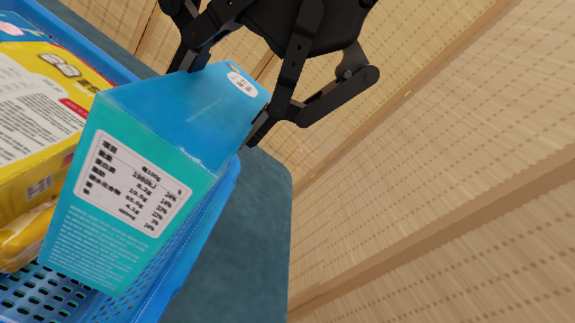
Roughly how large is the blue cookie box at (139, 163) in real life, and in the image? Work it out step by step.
Physical size ≈ 15.4 cm
Edge pixels: (66, 275), (200, 70)
Apparent size = sqrt((200 - 66)^2 + (275 - 70)^2) = 245 px
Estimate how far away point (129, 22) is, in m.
0.976
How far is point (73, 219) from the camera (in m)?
0.114
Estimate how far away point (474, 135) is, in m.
0.641
